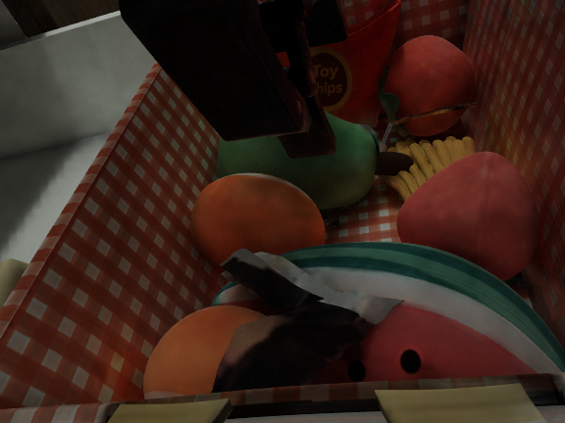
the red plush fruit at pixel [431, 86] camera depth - 0.247 m.
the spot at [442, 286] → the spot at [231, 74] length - 0.090 m.
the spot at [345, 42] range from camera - 0.257 m.
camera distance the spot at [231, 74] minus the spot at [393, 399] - 0.047 m.
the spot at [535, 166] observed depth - 0.180 m.
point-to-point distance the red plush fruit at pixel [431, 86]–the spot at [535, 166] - 0.085 m.
